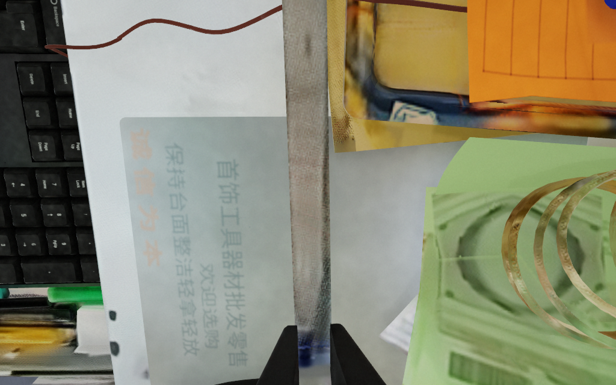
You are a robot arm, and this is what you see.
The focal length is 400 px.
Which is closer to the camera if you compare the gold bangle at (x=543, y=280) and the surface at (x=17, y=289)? the gold bangle at (x=543, y=280)
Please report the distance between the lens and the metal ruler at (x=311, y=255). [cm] 10 centimeters
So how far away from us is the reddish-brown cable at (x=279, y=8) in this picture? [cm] 12 centimeters
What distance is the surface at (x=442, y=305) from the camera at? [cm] 16 centimeters
